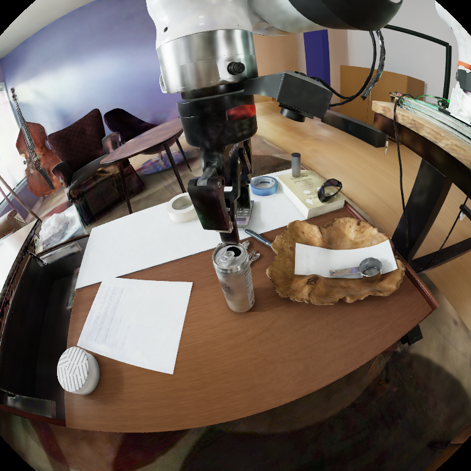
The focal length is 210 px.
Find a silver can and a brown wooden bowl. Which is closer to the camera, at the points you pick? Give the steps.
Silver can: pixel (235, 284), depth: about 33.1 cm
Brown wooden bowl: pixel (314, 292), depth: about 36.9 cm
Depths: 33.1 < 36.9
Closer: silver can
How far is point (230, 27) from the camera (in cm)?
10.4
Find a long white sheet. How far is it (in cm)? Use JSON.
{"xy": [140, 238], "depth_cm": 62.0}
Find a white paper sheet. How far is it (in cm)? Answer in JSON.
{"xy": [112, 319], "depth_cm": 42.4}
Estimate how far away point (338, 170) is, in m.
1.556
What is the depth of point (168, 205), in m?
0.656
